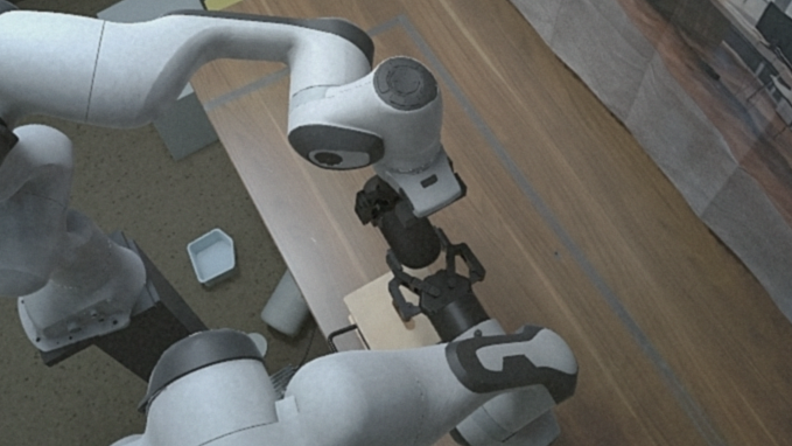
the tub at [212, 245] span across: 0.4 feet
